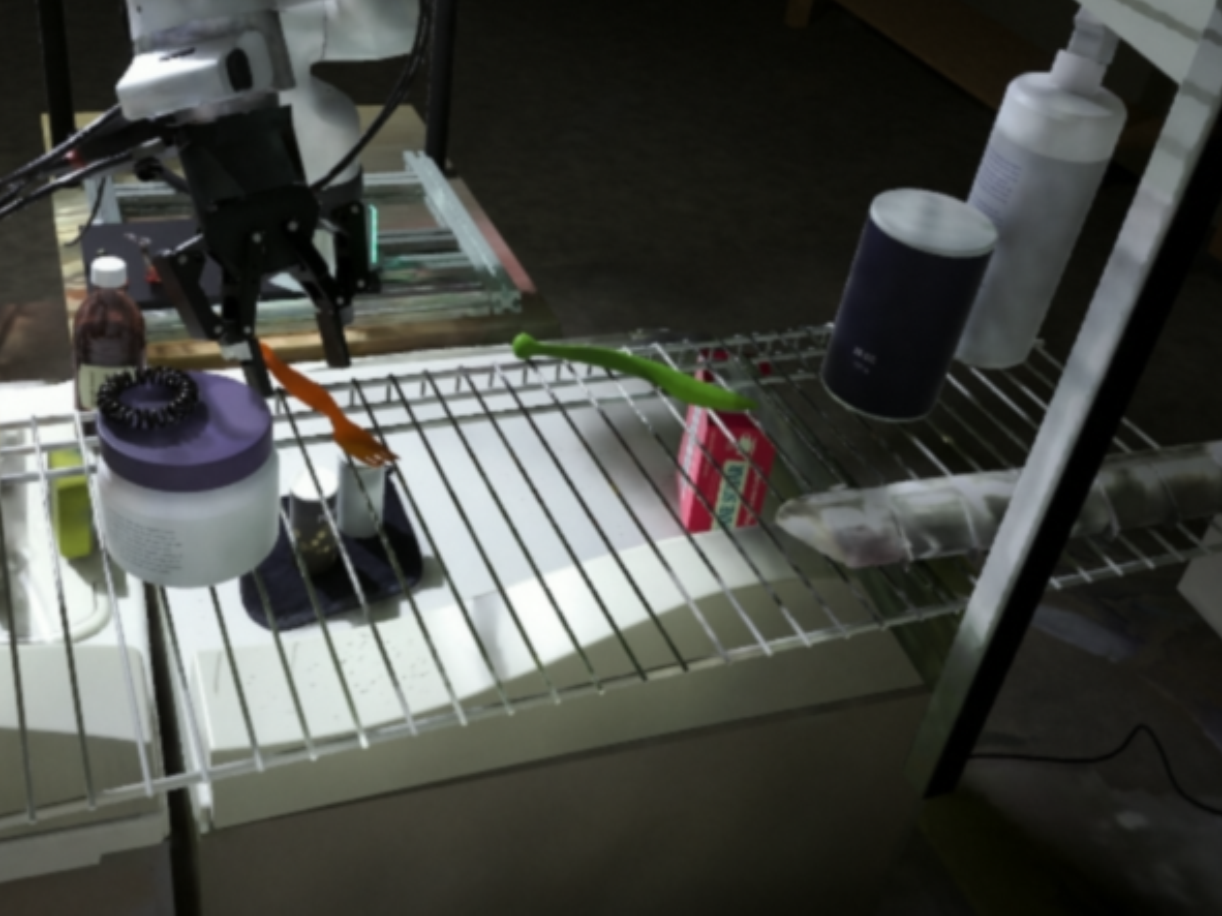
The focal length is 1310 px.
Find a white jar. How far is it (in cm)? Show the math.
Pixel: (195, 538)
Edge pixels: (103, 525), (278, 511)
Span in pixels = sqrt((278 - 103)**2 + (525 - 511)**2) = 176 px
True span ~ 9.1 cm
Depth = focal length * true span / span in pixels = 1310 * 9.1 / 176 = 67.7 cm
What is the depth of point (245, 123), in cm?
76.9
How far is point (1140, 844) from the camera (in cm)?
217.9
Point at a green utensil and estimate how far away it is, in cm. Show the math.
Pixel: (644, 369)
Edge pixels: (515, 340), (758, 405)
Span in pixels = sqrt((758 - 515)**2 + (405 - 340)**2) = 252 px
True span ~ 17.4 cm
Depth = focal length * true span / span in pixels = 1310 * 17.4 / 252 = 90.5 cm
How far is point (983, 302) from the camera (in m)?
0.954
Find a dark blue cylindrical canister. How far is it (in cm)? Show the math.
Pixel: (927, 232)
Edge pixels: (869, 417), (943, 194)
Span in pixels = sqrt((943 - 869)**2 + (417 - 194)**2) = 235 px
True span ~ 15.8 cm
Depth = focal length * true span / span in pixels = 1310 * 15.8 / 235 = 88.1 cm
